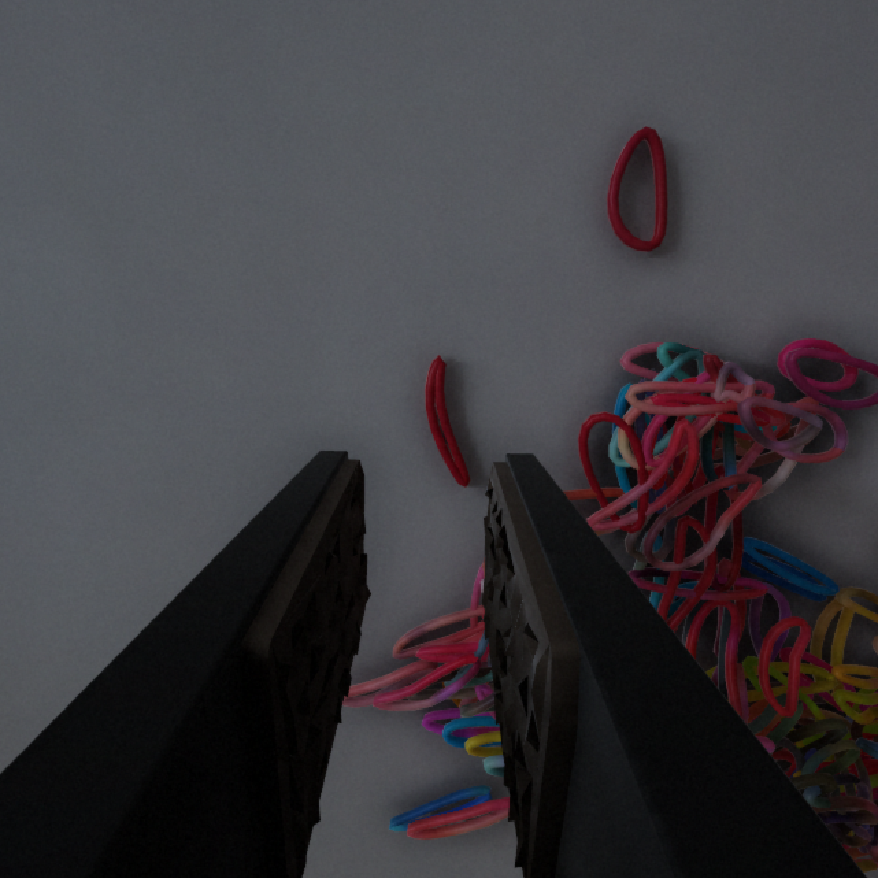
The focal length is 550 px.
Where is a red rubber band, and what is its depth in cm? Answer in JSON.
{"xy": [436, 367], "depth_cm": 10.5}
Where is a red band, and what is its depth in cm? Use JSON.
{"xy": [659, 236], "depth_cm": 9.8}
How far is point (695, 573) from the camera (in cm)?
11.7
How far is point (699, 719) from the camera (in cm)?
3.0
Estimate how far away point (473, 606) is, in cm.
12.1
